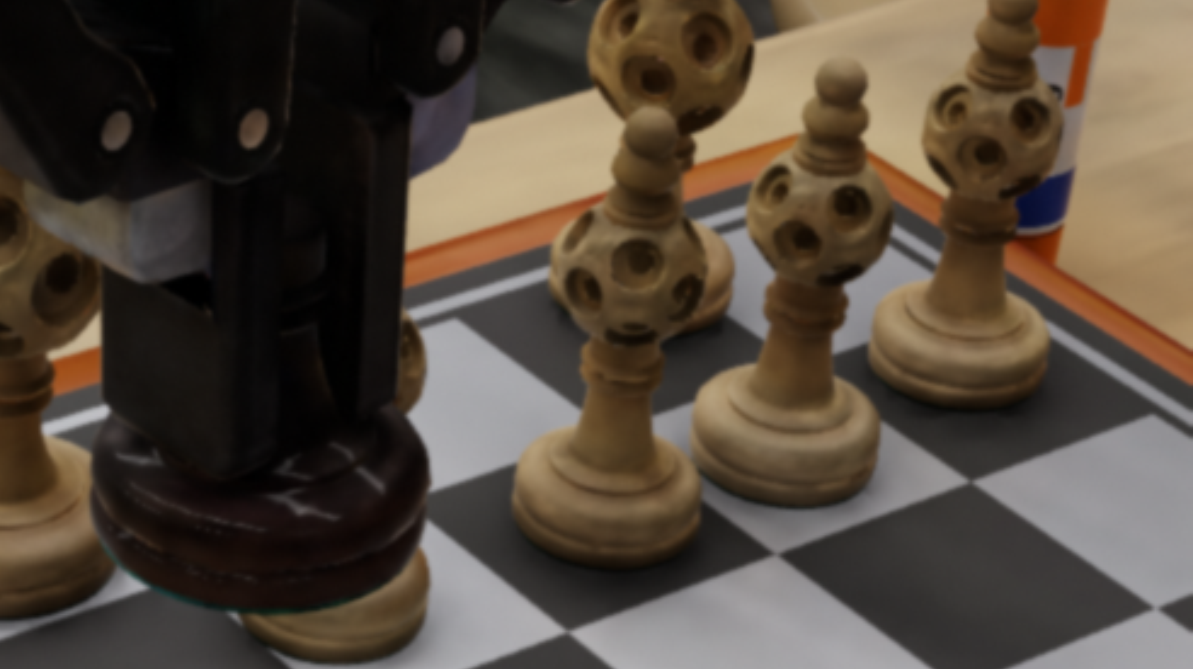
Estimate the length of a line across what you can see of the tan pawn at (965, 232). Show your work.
Real size ≈ 6.3 cm
Endpoints: (954, 411), (980, 19)
Apparent size = √((980 − 954)² + (411 − 19)²) = 393 px
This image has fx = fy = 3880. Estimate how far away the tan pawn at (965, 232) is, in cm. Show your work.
Depth = focal length × real size ÷ apparent size = 3880 × 6.3 ÷ 393 = 62.2 cm
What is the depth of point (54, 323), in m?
0.532
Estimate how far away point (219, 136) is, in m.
0.374
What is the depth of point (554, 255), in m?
0.631
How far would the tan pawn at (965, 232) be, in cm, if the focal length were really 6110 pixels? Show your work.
Depth = focal length × real size ÷ apparent size = 6110 × 6.3 ÷ 393 = 97.9 cm
